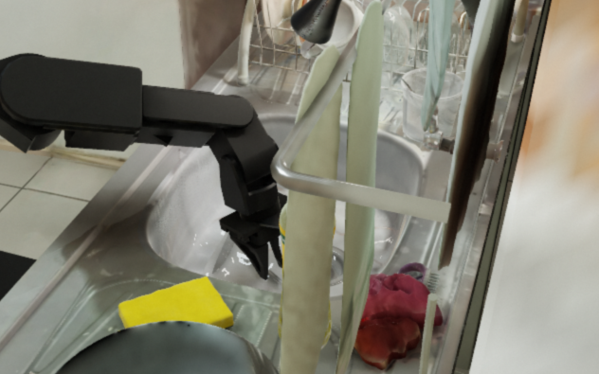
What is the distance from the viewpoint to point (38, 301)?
3.211 ft

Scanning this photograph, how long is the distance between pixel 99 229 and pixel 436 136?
0.45 metres

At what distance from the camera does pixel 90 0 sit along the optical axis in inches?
92.11

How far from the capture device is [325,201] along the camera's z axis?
1.691 ft

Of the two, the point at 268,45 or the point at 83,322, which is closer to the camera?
the point at 83,322

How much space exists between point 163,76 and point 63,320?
1.54 meters

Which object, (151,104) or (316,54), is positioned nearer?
(151,104)

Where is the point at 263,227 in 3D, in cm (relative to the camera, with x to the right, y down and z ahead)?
(-4.8, 5.5, 111.6)

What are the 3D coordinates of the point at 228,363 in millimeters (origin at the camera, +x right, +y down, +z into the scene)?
(-73, 183, 865)

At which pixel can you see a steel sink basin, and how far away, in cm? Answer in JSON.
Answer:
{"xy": [179, 178], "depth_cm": 121.3}

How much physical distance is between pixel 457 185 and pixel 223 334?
339mm

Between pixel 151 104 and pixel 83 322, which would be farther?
pixel 151 104

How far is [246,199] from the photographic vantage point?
109.1 cm

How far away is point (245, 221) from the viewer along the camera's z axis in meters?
1.13

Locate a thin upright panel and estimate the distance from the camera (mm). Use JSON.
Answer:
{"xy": [484, 70], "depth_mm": 618}

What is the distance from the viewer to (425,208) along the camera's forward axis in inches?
14.42

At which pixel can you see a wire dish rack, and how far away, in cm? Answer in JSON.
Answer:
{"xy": [249, 21], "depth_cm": 137.7}

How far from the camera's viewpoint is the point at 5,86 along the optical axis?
0.94 m

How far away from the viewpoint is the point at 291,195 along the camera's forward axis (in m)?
0.44

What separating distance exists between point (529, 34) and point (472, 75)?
3.183ft
